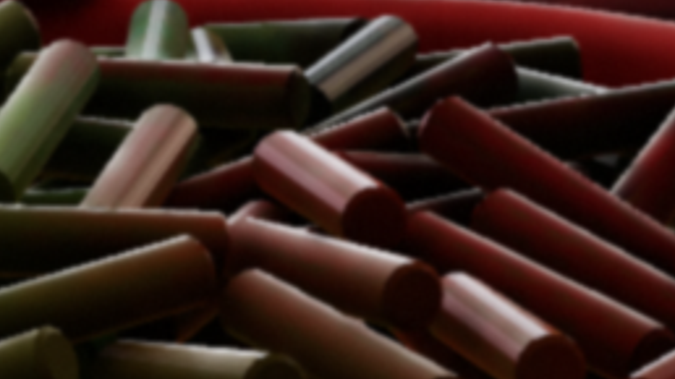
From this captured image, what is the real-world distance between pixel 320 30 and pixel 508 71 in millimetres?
44

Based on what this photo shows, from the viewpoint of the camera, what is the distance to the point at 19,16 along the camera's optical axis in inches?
24.17

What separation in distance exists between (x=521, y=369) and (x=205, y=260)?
4.3 cm

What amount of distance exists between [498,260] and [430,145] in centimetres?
2.7

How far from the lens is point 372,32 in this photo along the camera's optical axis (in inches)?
24.86

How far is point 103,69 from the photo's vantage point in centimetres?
60.5

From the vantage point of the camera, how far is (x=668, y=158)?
1.911 ft

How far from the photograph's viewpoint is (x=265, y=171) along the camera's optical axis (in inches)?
22.54

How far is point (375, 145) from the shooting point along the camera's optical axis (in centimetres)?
58.5

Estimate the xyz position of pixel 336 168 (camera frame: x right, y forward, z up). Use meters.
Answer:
(0.000, 0.555, 0.002)

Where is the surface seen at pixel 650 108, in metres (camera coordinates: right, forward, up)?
(0.037, 0.597, 0.009)

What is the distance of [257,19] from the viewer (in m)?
0.69

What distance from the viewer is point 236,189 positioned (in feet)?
1.90

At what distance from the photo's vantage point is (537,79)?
0.63 meters

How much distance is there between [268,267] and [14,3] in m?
0.08

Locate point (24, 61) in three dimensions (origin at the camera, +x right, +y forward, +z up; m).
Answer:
(-0.037, 0.609, 0.015)

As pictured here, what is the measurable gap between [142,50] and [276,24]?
0.04 meters
